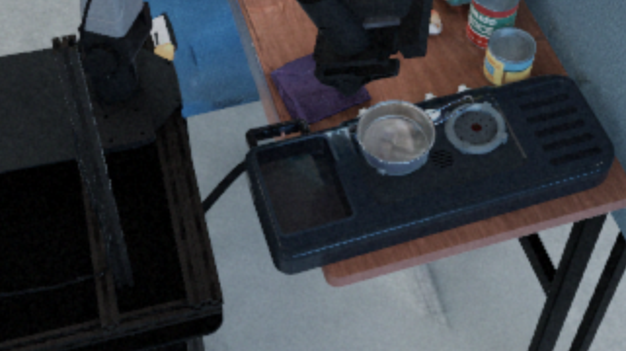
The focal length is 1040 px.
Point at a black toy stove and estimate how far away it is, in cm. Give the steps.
Position in the image: (305, 172)
Edge pixels: (255, 206), (592, 110)
Apparent size = sqrt((592 - 255)^2 + (206 - 110)^2) = 350 px
Real size ≈ 46.0 cm
Distance = focal length * real size / apparent size = 1040 * 46.0 / 350 = 136.7 cm
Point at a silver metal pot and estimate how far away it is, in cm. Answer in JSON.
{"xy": [412, 139], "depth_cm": 130.9}
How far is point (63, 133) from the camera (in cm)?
132.5
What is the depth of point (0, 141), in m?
1.308
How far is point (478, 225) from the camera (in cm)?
129.4
